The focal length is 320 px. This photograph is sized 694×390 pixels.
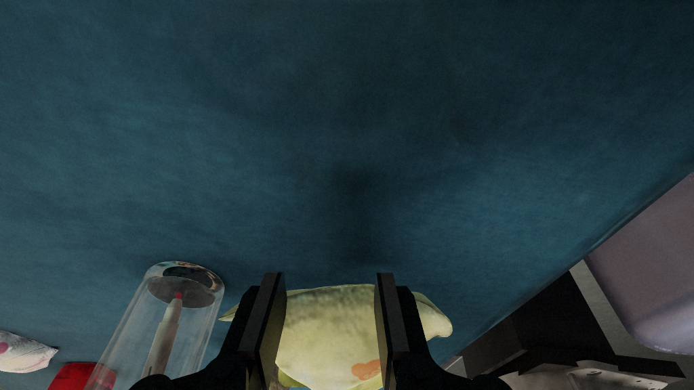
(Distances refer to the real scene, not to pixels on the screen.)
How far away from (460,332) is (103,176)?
36.4cm

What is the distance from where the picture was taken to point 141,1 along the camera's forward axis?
0.429 ft

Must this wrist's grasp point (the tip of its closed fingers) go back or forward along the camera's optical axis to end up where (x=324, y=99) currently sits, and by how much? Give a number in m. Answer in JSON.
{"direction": "forward", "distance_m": 0.032}

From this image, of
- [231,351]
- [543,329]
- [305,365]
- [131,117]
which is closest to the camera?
[231,351]

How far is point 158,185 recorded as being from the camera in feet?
0.671

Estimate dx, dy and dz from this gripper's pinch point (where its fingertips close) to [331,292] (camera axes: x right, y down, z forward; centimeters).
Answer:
(0.0, 0.1, 1.2)

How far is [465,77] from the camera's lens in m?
0.151

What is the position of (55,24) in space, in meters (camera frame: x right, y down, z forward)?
(-0.127, -0.074, 0.138)

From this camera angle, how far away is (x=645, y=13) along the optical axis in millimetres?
130

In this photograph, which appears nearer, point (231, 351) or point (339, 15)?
point (231, 351)

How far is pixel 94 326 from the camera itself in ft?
1.200

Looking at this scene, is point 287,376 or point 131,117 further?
point 287,376

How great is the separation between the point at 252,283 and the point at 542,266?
25.0 cm

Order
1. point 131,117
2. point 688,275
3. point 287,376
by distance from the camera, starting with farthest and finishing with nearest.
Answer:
point 688,275
point 287,376
point 131,117

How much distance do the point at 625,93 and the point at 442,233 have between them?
129 mm

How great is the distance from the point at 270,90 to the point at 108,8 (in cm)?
7.2

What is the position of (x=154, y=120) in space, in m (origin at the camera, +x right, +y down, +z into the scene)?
(-0.104, -0.040, 0.171)

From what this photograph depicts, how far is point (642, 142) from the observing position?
174 millimetres

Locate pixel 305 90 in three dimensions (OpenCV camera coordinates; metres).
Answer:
(-0.021, -0.052, 0.157)

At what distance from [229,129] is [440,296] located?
23.9 cm

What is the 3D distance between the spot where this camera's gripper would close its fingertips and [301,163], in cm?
8.9

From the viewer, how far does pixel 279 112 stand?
166mm

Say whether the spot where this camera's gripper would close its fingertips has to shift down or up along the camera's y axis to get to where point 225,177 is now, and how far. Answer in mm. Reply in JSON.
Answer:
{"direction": "up", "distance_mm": 53}

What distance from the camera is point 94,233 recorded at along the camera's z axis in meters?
0.242

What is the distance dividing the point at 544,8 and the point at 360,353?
0.160 metres

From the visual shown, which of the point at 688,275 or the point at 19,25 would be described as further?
the point at 688,275

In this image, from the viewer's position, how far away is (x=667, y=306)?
29.5 centimetres
